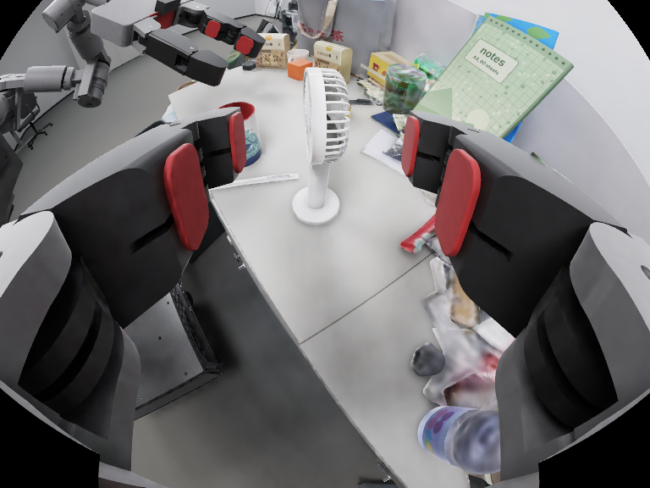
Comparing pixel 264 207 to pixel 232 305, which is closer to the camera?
pixel 264 207

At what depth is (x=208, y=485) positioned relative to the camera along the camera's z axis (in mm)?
698

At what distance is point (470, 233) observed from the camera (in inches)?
2.66

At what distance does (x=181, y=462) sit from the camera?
74.0 centimetres

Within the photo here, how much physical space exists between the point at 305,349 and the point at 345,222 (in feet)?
0.624

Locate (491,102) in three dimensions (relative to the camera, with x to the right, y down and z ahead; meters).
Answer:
(0.288, -0.246, 0.333)

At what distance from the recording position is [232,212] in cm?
38.4

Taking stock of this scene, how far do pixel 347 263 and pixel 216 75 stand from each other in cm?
33.0

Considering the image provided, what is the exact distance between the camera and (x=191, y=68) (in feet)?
0.893

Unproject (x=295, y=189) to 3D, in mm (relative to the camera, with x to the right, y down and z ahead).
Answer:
(-47, -89, 410)

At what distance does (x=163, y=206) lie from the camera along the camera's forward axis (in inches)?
2.43

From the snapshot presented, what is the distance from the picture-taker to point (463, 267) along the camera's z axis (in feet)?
0.232

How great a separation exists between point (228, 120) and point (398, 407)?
0.323m

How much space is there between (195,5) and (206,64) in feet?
0.651

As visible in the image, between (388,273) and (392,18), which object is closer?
(388,273)

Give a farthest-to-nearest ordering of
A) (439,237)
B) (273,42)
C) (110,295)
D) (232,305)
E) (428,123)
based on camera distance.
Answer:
1. (232,305)
2. (273,42)
3. (428,123)
4. (439,237)
5. (110,295)

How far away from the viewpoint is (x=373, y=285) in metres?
0.332
